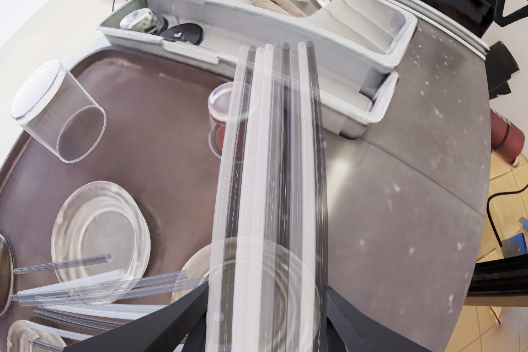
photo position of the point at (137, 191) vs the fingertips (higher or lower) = higher
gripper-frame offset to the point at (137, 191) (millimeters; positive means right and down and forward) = (-127, -13, 108)
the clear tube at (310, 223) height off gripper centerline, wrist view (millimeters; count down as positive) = -32
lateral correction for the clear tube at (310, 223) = right
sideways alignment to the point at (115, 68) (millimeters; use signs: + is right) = -219
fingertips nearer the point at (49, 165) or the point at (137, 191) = point at (137, 191)
